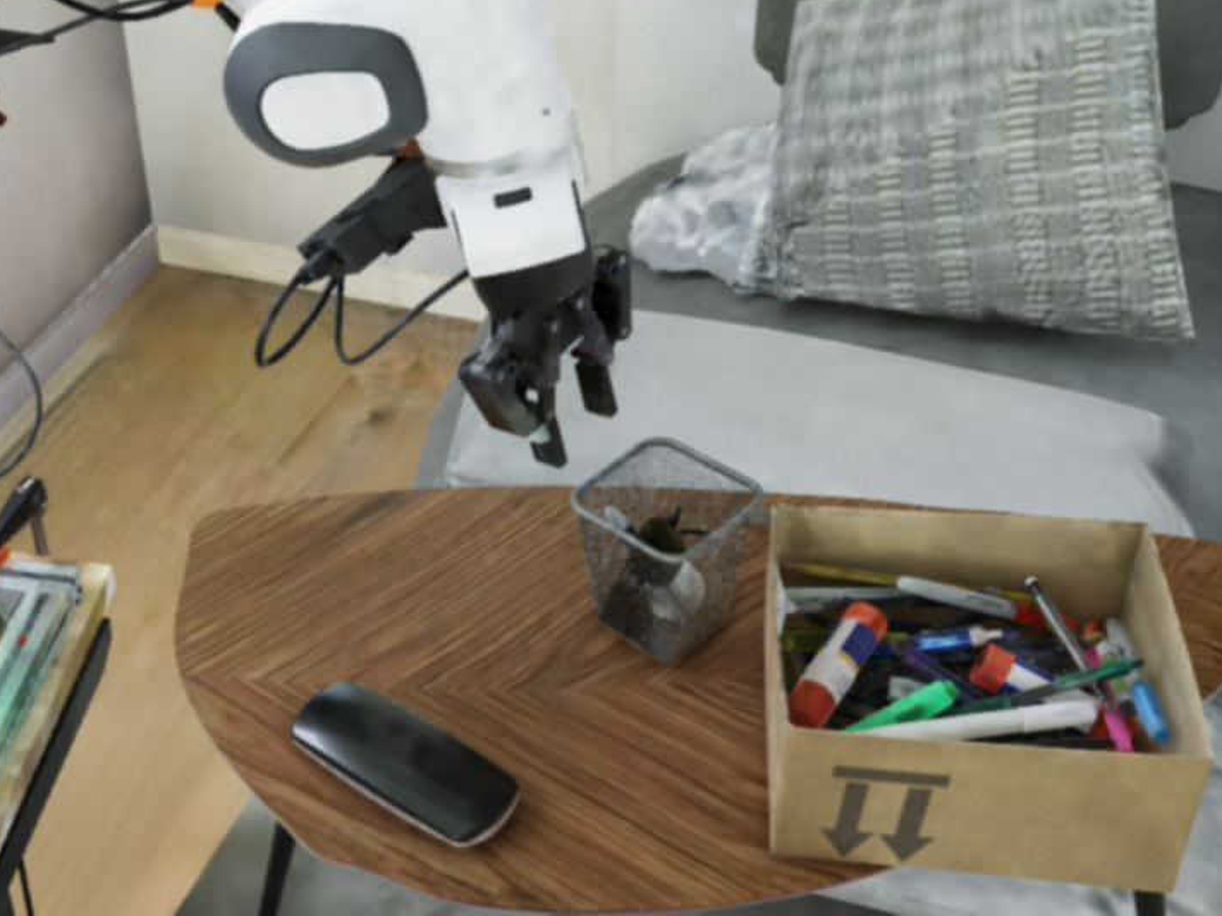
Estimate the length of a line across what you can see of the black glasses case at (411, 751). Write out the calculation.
True span ≈ 6.5 cm
Edge pixels: (378, 804), (430, 722)
Span in the image = sqrt((430 - 378)^2 + (804 - 722)^2) = 97 px
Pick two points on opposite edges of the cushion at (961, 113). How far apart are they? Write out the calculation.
True span ≈ 46.7 cm
Edge pixels: (782, 94), (1164, 135)
Span in the image = sqrt((1164 - 782)^2 + (135 - 94)^2) = 384 px
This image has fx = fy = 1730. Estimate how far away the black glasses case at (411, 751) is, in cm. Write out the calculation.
Depth = focal length * true span / span in the image = 1730 * 6.5 / 97 = 115.9 cm
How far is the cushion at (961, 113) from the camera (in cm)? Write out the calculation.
Depth = focal length * true span / span in the image = 1730 * 46.7 / 384 = 210.4 cm
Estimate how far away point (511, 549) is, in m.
1.28
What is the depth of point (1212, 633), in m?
1.16
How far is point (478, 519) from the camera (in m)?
1.31
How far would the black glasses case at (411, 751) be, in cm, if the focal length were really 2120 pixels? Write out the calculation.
Depth = focal length * true span / span in the image = 2120 * 6.5 / 97 = 142.1 cm
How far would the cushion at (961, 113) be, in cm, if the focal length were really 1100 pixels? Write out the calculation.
Depth = focal length * true span / span in the image = 1100 * 46.7 / 384 = 133.8 cm
